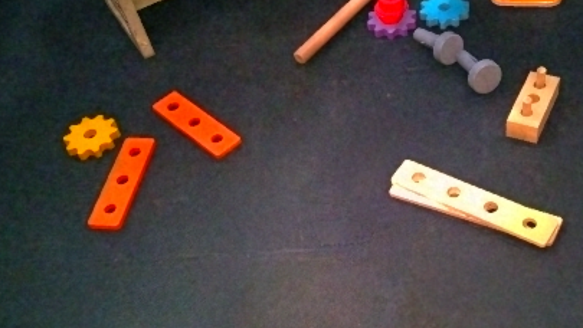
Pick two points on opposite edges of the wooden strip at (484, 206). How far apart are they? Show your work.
Physical size ~ 15.0 cm
Opposite edges: (396, 171), (552, 234)
Apparent size = sqrt((552 - 396)**2 + (234 - 171)**2) = 168 px
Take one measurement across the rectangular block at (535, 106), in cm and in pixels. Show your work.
Physical size ~ 3.4 cm
Opposite edges: (516, 97), (549, 112)
Apparent size = sqrt((549 - 516)**2 + (112 - 97)**2) = 36 px
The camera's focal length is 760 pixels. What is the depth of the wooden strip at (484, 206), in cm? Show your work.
Distance from the camera = focal length * physical size / apparent size = 760 * 15.0 / 168 = 67.9 cm
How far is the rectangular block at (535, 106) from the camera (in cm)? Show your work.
Distance from the camera = focal length * physical size / apparent size = 760 * 3.4 / 36 = 71.8 cm
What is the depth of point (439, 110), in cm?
74.8
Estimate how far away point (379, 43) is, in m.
0.818
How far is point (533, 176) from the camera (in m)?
0.685
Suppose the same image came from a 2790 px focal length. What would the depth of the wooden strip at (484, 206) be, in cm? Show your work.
Distance from the camera = focal length * physical size / apparent size = 2790 * 15.0 / 168 = 249.1 cm
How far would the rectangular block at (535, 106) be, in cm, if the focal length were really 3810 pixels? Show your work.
Distance from the camera = focal length * physical size / apparent size = 3810 * 3.4 / 36 = 359.8 cm
